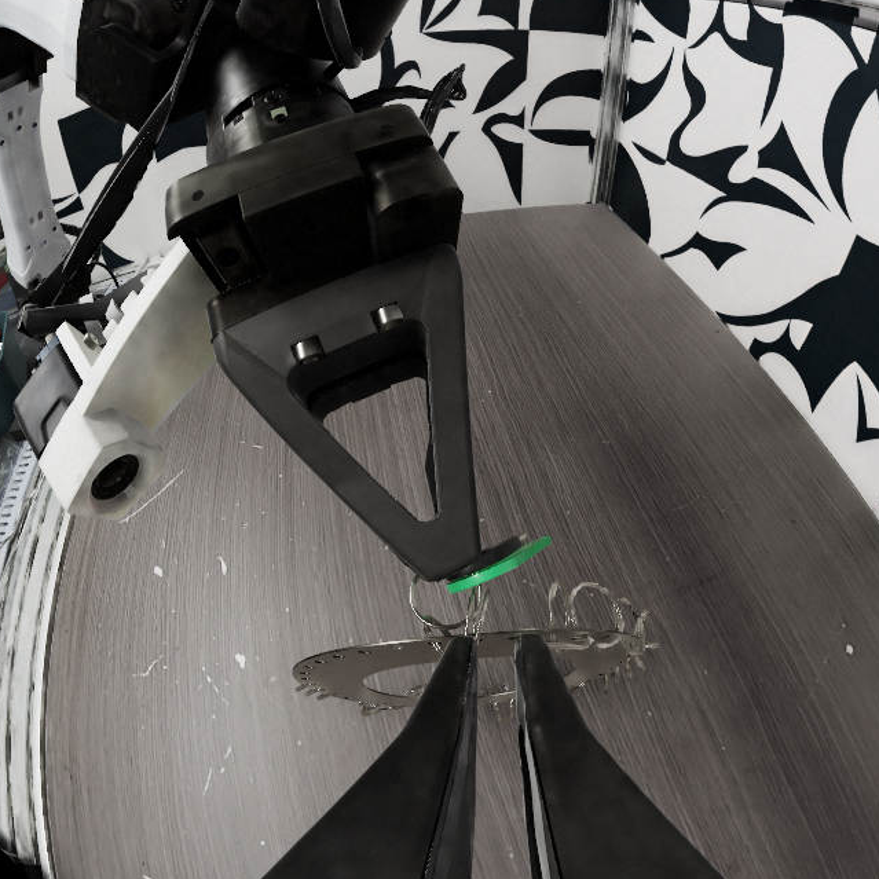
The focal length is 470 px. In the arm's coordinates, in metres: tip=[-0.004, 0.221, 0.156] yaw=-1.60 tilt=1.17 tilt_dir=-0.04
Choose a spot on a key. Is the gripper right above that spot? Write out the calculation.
Key: at (504, 555)
Going straight down, the gripper lands at: (495, 725)
Gap right in the picture ≈ 0.002 m
Gap up in the picture ≈ 0.029 m
Picture right, in the arm's axes = (cos(yaw), sin(yaw)) = (cos(-1.60), sin(-1.60)) = (-0.029, -1.000)
Picture up, in the arm's axes = (-sin(yaw), cos(yaw)) = (1.000, -0.029)
Move = gap right × picture right + gap up × picture up = 0.002 × (-0.029, -1.000) + 0.029 × (1.000, -0.029) = (0.029, -0.003) m
Goal = tip + move = (-0.004, 0.221) + (0.029, -0.003) = (0.025, 0.218) m
Distance to move = √(0.029² + (-0.003)²) = 0.029 m
Lined up (within 0.02 m)? 0.029 ≥ 0.02, so no
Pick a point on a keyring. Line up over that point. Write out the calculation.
Keyring: at (614, 655)
Going straight down, the gripper lands at: (495, 725)
Gap right in the picture ≈ 0.047 m
Gap up in the picture ≈ 0.017 m
Picture right, in the arm's axes = (cos(yaw), sin(yaw)) = (cos(-1.60), sin(-1.60)) = (-0.029, -1.000)
Picture up, in the arm's axes = (-sin(yaw), cos(yaw)) = (1.000, -0.029)
Move = gap right × picture right + gap up × picture up = 0.047 × (-0.029, -1.000) + 0.017 × (1.000, -0.029) = (0.016, -0.047) m
Goal = tip + move = (-0.004, 0.221) + (0.016, -0.047) = (0.012, 0.174) m
Distance to move = √(0.016² + (-0.047)²) = 0.050 m
Lined up before moving (within 0.02 m)? 0.050 ≥ 0.02, so no
